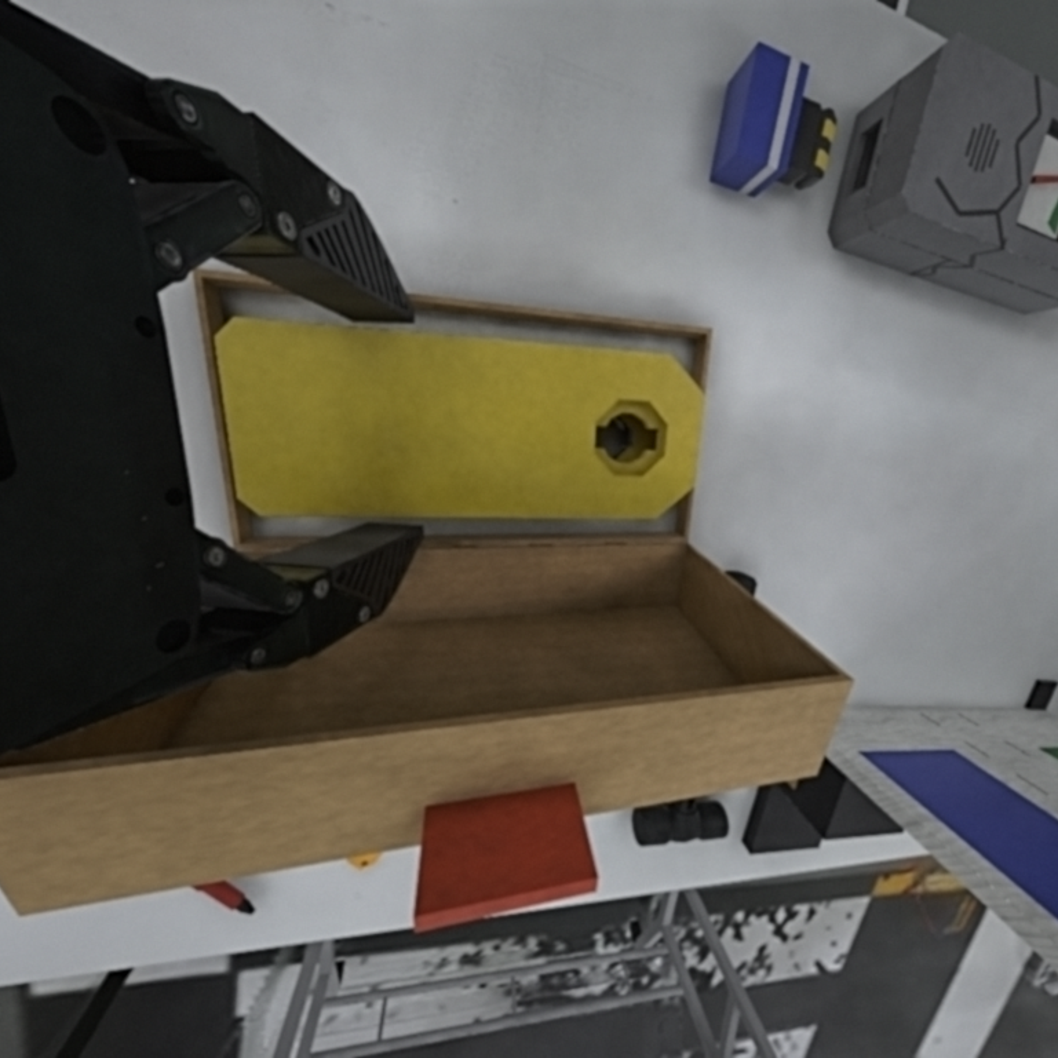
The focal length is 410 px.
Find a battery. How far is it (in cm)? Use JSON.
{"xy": [780, 131], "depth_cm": 19.5}
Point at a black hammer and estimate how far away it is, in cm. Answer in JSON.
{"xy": [661, 823], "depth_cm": 28.8}
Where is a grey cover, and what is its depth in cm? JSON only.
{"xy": [959, 192], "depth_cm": 20.2}
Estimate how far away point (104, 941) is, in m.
0.237
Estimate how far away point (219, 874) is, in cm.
10.9
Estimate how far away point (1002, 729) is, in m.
0.337
